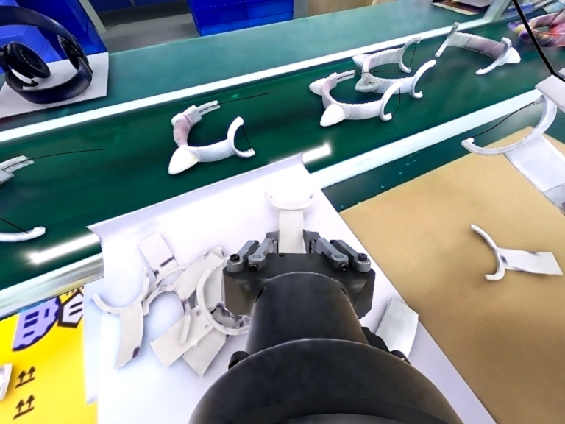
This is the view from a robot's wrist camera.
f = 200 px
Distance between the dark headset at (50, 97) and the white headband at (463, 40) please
It's about 1077 mm.
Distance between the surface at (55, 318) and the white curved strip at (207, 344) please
It's about 184 mm.
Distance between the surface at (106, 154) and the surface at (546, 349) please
It's about 669 mm.
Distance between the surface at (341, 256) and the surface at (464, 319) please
It's about 201 mm.
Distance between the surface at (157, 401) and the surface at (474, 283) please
It's about 356 mm.
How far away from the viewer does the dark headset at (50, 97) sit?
About 441 mm from the camera.
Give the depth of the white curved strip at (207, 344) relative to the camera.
Somewhere near 193 mm.
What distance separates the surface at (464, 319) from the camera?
The camera is 212 mm from the surface at (464, 319).
